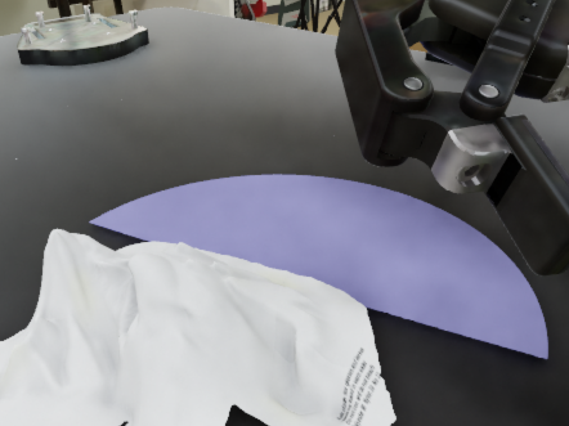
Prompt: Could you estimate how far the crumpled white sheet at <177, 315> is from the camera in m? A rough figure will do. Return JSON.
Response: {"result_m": 0.20}

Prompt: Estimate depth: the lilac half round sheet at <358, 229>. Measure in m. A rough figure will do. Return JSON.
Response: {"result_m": 0.33}

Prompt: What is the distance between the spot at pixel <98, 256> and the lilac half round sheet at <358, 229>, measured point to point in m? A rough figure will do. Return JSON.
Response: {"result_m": 0.16}

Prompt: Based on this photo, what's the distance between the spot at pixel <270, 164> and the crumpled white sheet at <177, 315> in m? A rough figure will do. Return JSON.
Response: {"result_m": 0.24}

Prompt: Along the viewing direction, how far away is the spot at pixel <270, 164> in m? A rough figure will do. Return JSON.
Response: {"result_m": 0.42}

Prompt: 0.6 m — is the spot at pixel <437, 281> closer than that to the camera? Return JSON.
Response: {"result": true}

